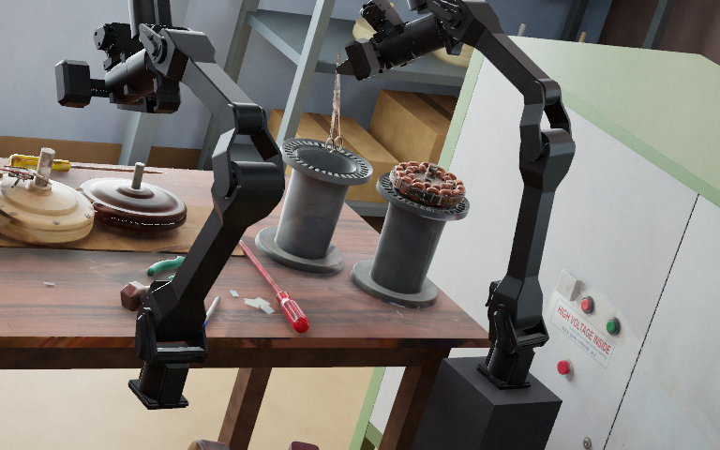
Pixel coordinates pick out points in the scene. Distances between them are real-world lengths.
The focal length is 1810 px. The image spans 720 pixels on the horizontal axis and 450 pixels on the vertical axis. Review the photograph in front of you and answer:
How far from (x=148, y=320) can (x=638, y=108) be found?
1.33 metres

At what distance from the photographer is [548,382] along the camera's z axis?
3.39 m

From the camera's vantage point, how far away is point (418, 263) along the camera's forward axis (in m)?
2.96

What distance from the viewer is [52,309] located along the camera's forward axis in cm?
259.1

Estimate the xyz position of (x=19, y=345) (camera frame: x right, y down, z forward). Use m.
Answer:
(-0.470, 0.166, 2.496)

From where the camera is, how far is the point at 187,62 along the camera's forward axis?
235.8 cm

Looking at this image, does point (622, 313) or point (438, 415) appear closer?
point (438, 415)

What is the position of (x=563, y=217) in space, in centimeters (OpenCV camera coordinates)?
(37.9, -1.5, 336.2)

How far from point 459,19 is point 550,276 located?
2.541 ft

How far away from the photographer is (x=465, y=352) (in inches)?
141.43

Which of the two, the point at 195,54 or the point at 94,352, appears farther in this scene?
the point at 94,352

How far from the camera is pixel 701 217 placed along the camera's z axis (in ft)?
10.10

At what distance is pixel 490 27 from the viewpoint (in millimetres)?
2763

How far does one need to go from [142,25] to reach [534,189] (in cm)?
66.6

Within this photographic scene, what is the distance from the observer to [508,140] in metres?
3.49

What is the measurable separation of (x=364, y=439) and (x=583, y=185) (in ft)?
2.84

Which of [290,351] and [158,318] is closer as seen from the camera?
[158,318]
